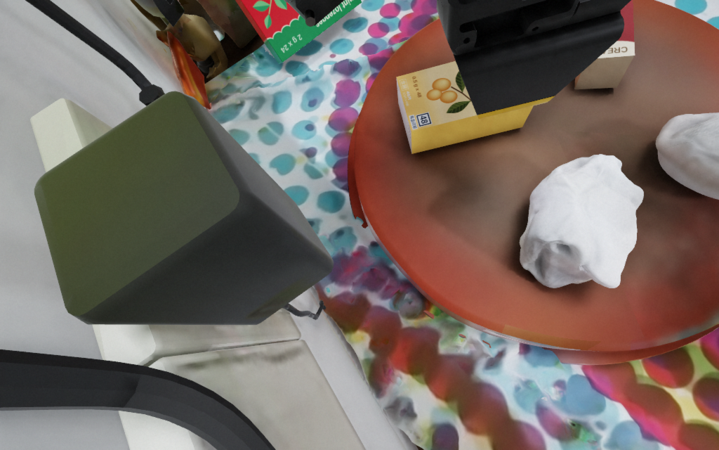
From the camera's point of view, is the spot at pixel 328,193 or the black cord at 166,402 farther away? the spot at pixel 328,193
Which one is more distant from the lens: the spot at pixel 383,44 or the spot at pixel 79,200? the spot at pixel 383,44
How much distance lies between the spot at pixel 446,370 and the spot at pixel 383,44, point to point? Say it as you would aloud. three hundred twenty-two millimetres
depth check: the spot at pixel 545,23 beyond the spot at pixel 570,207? no
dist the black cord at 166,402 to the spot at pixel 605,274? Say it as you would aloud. one hundred ninety-six millimetres
